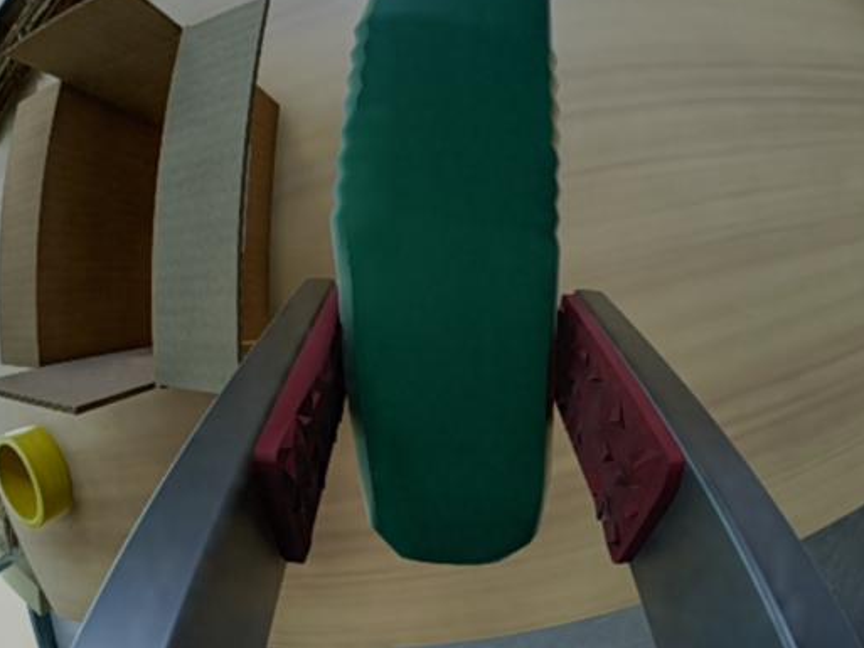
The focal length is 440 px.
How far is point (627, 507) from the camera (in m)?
0.04
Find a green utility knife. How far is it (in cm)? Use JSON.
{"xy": [477, 167], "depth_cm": 5.2}
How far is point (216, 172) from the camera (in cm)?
14.1
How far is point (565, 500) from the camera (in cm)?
25.2
